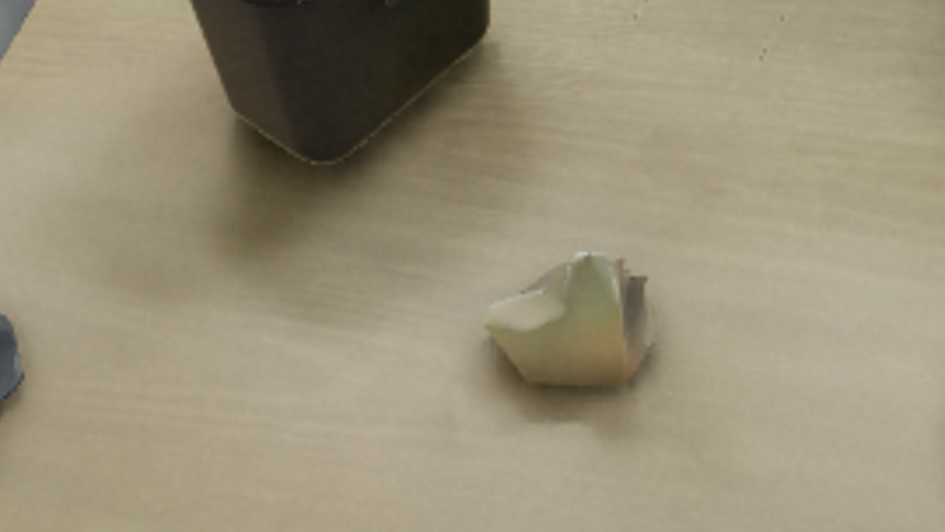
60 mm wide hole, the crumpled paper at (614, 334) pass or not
nope
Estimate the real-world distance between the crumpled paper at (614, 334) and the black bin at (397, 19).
roughly 227 mm
